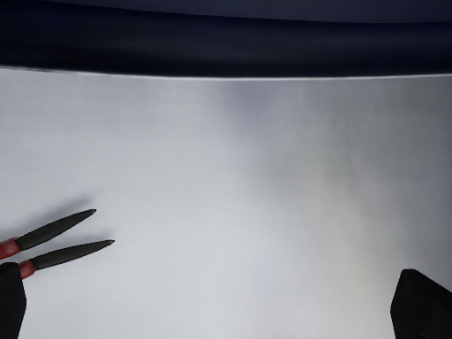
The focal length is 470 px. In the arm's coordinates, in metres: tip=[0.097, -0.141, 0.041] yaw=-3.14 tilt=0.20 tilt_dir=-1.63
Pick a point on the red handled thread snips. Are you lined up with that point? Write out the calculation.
Red handled thread snips: pixel (40, 235)
Where the gripper would land: (209, 174)
Gap right in the image ≈ -0.066 m
Gap up in the image ≈ -0.026 m
Image right, in the arm's axes = (cos(yaw), sin(yaw)) = (cos(-3.14), sin(-3.14)) = (-1.000, -0.002)
Image up, in the arm's axes = (-sin(yaw), cos(yaw)) = (0.002, -1.000)
Move = gap right × image right + gap up × image up = -0.066 × (-1.000, -0.002) + (-0.026) × (0.002, -1.000) = (0.066, 0.026) m
Target = tip + move = (0.097, -0.141) + (0.066, 0.026) = (0.163, -0.115) m
Distance to move = √(0.066² + 0.026²) = 0.071 m
Lined up (within 0.02 m)? 0.071 ≥ 0.02, so no
